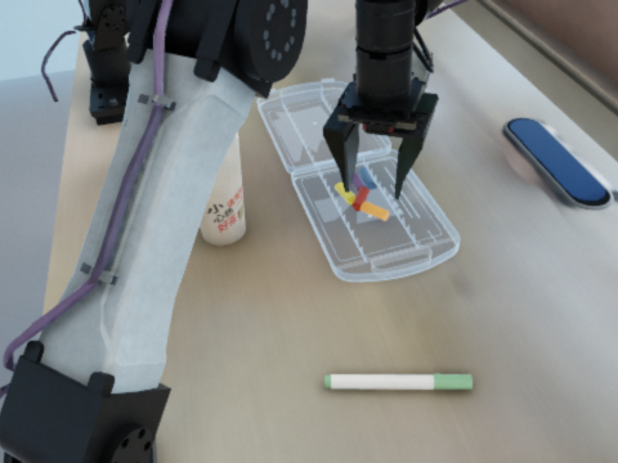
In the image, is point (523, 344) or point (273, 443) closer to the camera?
point (273, 443)

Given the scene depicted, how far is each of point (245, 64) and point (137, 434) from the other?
0.727 feet

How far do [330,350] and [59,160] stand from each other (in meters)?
1.949

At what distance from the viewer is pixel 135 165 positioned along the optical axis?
13.93 inches

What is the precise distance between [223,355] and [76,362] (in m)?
0.236

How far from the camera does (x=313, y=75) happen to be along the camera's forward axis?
1.004 meters

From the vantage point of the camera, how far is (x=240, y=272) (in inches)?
26.34

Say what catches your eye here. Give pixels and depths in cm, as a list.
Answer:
- white marker (428, 385): 53.4 cm

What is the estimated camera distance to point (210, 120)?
367 millimetres

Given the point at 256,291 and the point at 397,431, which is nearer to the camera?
the point at 397,431

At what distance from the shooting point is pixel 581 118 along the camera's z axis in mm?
699

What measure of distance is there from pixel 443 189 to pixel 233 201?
0.257 meters

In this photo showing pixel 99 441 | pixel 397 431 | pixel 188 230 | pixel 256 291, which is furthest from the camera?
pixel 256 291

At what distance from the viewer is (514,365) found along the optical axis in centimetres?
55.2

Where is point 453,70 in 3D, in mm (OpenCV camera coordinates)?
(229, -256, 986)

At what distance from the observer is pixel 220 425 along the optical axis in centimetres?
52.9

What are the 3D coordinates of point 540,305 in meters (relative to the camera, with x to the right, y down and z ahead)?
(0.225, 0.072, 0.603)

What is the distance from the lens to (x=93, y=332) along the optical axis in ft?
1.170
